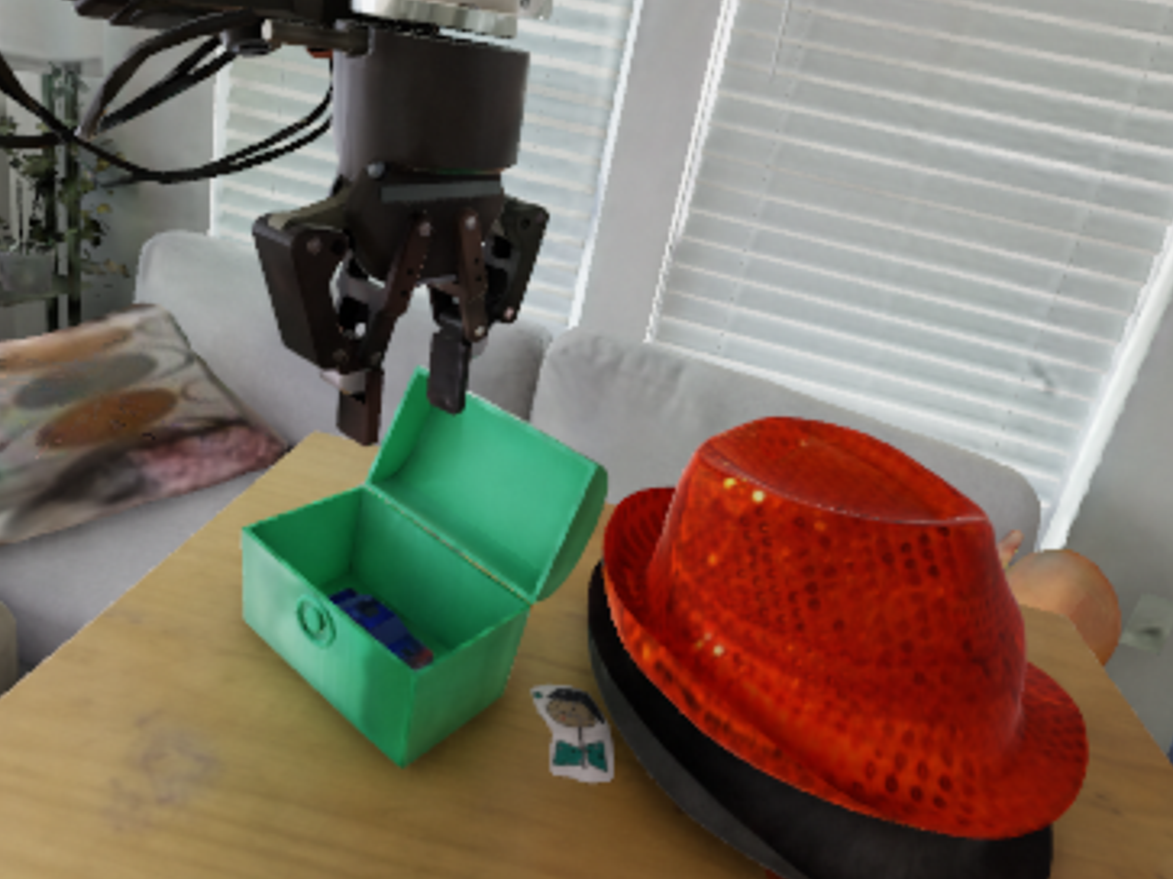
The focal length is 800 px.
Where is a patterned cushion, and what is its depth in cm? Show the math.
Pixel: (56, 431)
Edge pixels: (50, 332), (102, 516)
Span in pixels = sqrt((102 - 50)**2 + (516 - 332)**2) = 191 px
Physical span ~ 31.3 cm
Distance from the camera = focal length * physical span / span in pixels = 800 * 31.3 / 191 = 131.1 cm
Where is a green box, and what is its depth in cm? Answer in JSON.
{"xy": [502, 486], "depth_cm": 45.2}
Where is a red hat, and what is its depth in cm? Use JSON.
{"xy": [854, 563], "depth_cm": 34.8}
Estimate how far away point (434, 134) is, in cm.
29.3
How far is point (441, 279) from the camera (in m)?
0.35
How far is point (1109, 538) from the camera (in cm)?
149.2
